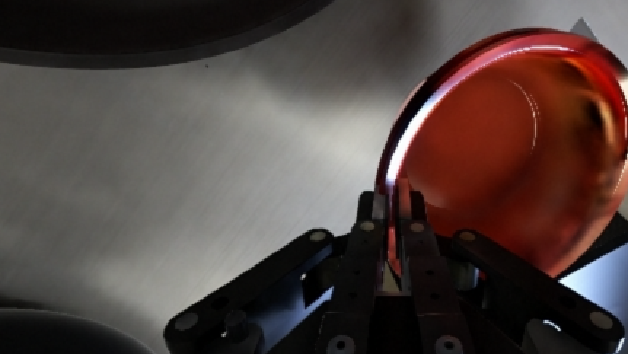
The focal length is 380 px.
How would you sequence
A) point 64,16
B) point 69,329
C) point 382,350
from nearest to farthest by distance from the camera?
point 382,350
point 64,16
point 69,329

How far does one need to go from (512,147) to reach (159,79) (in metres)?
0.218

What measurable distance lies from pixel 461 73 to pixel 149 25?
14.0 cm

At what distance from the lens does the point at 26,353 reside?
250 mm

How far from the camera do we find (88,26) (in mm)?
178

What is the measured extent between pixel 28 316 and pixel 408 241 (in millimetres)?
243

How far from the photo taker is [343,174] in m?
0.278

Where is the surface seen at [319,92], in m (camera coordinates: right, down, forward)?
(0.007, -0.056, 0.244)

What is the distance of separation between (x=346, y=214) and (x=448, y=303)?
195 mm

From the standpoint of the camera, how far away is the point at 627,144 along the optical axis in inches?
7.11

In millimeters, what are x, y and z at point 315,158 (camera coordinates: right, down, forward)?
(5, -15, 268)

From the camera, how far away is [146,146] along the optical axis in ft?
0.816

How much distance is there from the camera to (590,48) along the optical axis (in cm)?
14.8

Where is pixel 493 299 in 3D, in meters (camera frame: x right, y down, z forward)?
(0.061, 0.040, 0.122)

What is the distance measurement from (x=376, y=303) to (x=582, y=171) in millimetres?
181

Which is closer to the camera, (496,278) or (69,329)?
(496,278)

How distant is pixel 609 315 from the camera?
3.75 inches

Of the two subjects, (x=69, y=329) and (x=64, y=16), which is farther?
(x=69, y=329)

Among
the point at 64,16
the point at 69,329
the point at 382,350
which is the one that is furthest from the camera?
the point at 69,329

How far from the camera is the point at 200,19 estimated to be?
181mm

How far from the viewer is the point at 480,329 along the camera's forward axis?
100 mm

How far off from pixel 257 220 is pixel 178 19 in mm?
149
